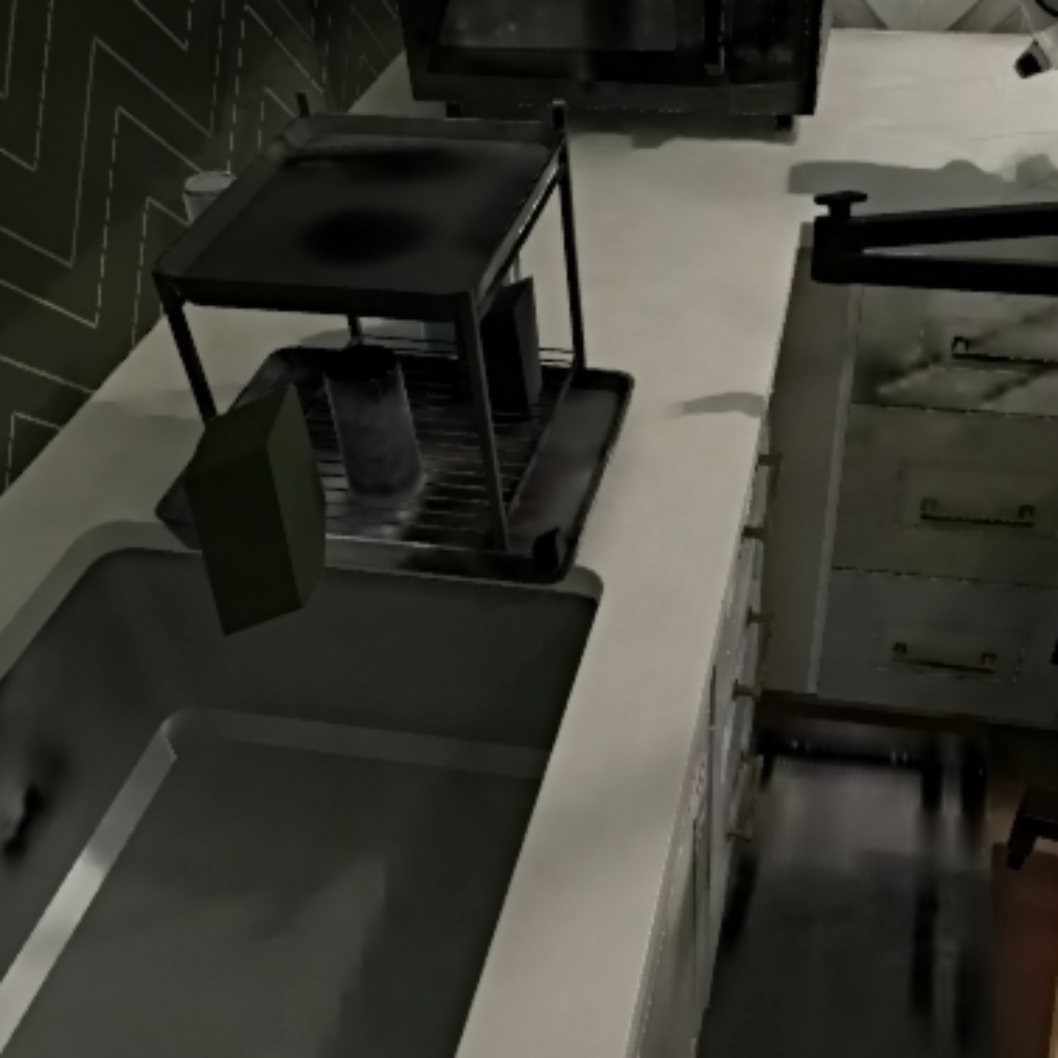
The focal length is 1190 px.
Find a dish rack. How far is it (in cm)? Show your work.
Pixel: (509, 486)
Endpoints: (341, 112), (414, 572)
Size in the image = √((414 − 341)² + (572 − 112)²) = 466 px
Real size ≈ 39.3 cm
Depth = focal length × real size / size in the image = 1190 × 39.3 / 466 = 100.4 cm
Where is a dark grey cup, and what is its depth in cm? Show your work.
Pixel: (374, 453)
Endpoints: (356, 345), (391, 504)
Size in the image = √((391 − 356)² + (504 − 345)²) = 163 px
Real size ≈ 12.2 cm
Depth = focal length × real size / size in the image = 1190 × 12.2 / 163 = 89.1 cm
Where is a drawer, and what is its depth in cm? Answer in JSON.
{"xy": [902, 655], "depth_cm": 181.0}
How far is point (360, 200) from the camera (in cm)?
89.9
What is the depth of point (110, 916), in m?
1.041
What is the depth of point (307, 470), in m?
0.809
